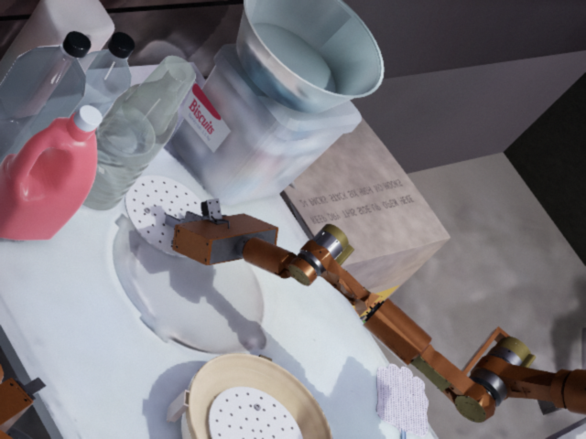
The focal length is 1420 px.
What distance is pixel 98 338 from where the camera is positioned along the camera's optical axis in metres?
2.149

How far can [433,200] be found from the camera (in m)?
4.143

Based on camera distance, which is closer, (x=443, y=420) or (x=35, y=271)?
(x=35, y=271)

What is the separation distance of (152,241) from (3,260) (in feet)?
0.933

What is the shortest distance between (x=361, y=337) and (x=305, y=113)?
0.411 m

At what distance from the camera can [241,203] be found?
2523 mm

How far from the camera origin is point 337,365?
2.409 meters

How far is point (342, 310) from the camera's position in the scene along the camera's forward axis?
2.502m

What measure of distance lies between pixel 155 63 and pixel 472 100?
1.443 metres

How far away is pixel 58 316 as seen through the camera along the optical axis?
83.89 inches

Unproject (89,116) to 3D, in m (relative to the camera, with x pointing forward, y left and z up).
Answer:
(2.042, 0.293, 0.148)

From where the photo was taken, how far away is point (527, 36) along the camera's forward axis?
12.177 ft

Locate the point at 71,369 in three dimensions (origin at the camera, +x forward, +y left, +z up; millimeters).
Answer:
(2086, 324, -220)

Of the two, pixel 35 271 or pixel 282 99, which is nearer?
pixel 35 271

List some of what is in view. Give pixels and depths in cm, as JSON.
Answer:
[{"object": "fly swatter", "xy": [400, 385], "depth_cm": 246.2}, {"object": "red jug", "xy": [66, 168], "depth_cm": 208.2}, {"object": "whitish storage box", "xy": [214, 120], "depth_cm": 241.1}, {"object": "round basin", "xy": [310, 37], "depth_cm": 249.7}]

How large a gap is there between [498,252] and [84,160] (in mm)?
2286

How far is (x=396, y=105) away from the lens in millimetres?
3609

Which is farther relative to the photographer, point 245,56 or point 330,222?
point 330,222
